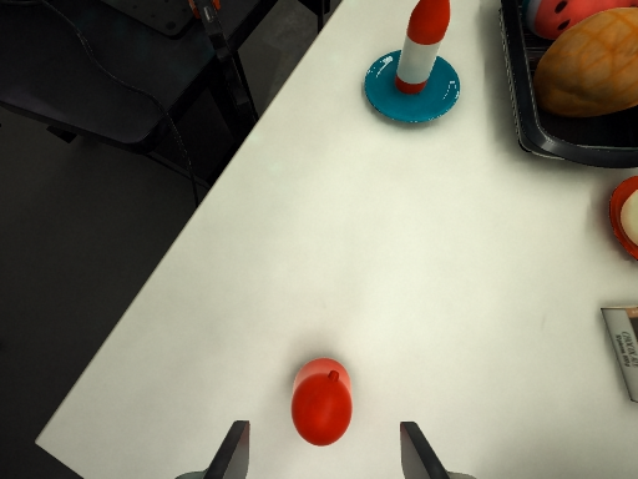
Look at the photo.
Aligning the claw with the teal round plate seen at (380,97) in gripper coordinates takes 6.4 cm right and 25.7 cm up.
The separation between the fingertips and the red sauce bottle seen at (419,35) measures 29.6 cm.
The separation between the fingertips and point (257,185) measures 20.8 cm.
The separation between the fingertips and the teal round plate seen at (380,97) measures 29.4 cm.
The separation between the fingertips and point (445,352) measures 14.4 cm.
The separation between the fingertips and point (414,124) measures 28.1 cm.
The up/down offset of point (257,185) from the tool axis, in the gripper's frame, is 15.8 cm up.
